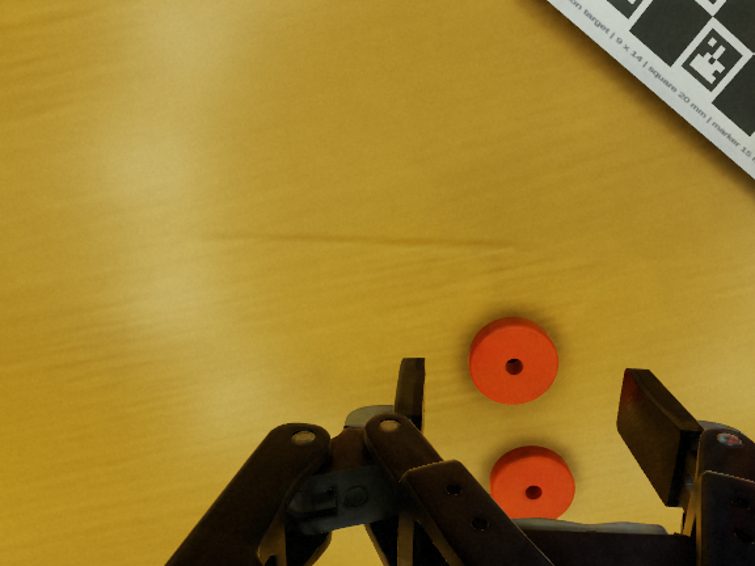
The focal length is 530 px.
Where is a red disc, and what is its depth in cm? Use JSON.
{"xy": [507, 337], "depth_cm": 21.1}
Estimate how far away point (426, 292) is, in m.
0.22
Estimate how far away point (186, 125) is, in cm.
19.8
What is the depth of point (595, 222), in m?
0.21
